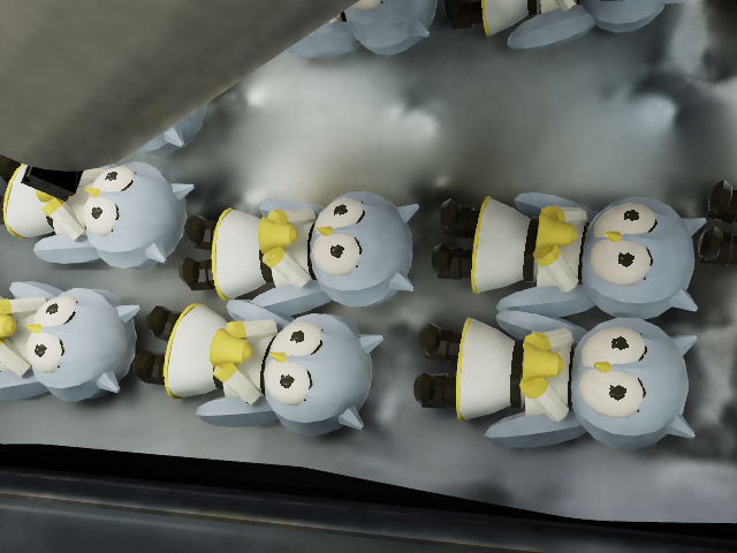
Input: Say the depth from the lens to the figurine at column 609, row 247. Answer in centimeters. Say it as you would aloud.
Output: Eighteen centimetres
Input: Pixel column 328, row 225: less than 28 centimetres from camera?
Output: Yep
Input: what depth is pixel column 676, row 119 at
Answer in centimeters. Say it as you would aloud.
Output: Twenty-two centimetres
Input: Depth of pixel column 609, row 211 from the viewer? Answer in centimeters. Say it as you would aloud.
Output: Nineteen centimetres
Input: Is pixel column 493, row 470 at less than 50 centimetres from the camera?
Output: Yep
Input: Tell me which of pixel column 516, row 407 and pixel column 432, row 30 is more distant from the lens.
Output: Pixel column 432, row 30
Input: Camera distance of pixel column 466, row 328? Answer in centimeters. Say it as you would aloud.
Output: Nineteen centimetres
